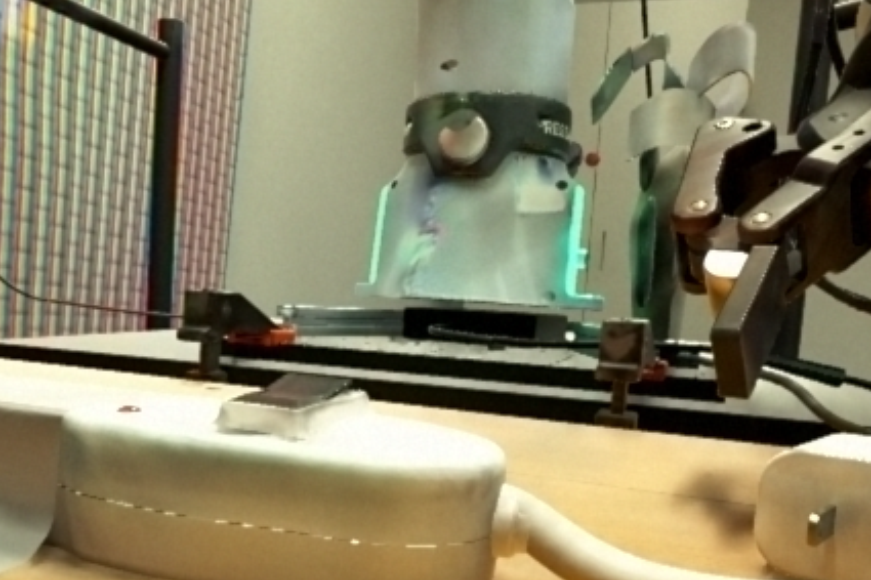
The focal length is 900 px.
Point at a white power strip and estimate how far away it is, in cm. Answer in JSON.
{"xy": [423, 496], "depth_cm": 14.9}
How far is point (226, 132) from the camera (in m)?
1.853
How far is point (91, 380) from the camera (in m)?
0.466
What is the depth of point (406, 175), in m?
0.646
